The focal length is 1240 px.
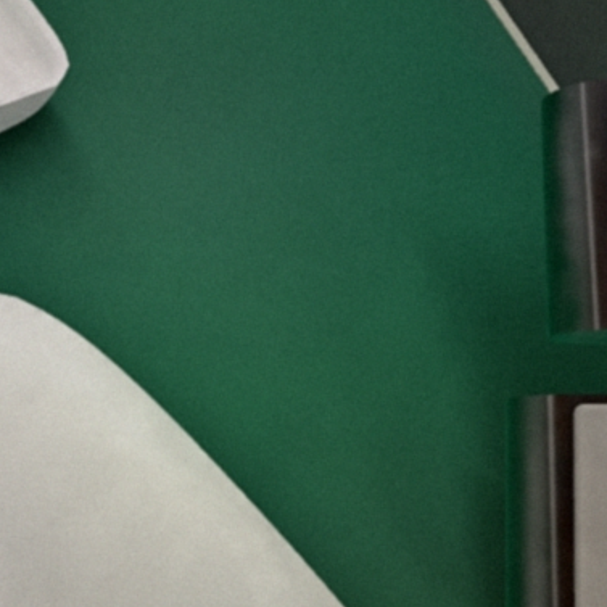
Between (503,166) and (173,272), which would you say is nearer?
(173,272)

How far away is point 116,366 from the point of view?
142mm

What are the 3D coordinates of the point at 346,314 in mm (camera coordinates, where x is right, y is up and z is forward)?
(6, -2, 168)

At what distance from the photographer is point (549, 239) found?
0.146 meters

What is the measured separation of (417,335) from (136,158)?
45mm

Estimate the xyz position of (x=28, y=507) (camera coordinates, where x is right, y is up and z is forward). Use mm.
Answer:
(-28, -21, 126)

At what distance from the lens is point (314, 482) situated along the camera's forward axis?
153mm

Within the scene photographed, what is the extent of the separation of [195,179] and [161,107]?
0.011m

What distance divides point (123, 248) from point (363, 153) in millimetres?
44

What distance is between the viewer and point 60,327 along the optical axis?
14.1 cm

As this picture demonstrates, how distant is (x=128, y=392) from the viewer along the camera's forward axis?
0.456ft

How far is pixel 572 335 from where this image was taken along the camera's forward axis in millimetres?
144

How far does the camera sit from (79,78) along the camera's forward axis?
0.165 metres

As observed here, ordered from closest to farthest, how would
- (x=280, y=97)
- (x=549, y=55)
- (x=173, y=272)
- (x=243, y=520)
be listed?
(x=243, y=520), (x=173, y=272), (x=280, y=97), (x=549, y=55)

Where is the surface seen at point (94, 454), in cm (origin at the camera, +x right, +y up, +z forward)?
(-2.2, -1.6, 13.2)

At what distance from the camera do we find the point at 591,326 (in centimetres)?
13.9

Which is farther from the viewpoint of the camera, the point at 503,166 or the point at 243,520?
the point at 503,166

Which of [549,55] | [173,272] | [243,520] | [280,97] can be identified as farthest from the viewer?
[549,55]

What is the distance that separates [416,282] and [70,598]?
0.074m

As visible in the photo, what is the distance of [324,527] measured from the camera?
15.1cm
